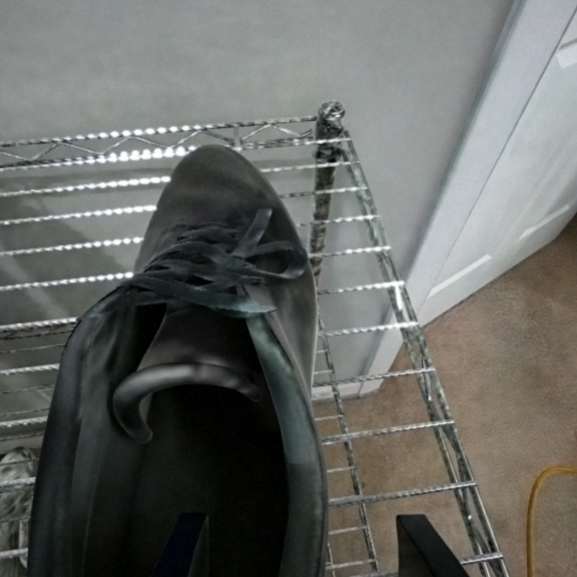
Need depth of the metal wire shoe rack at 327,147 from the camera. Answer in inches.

14.3 in.

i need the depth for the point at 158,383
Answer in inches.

5.7 in.

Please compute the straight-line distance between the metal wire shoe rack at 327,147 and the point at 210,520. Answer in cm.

30.3 cm.

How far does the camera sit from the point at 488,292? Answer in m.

1.335 m.

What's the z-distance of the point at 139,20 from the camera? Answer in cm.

33.1 cm.

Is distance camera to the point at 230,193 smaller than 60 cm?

Yes.

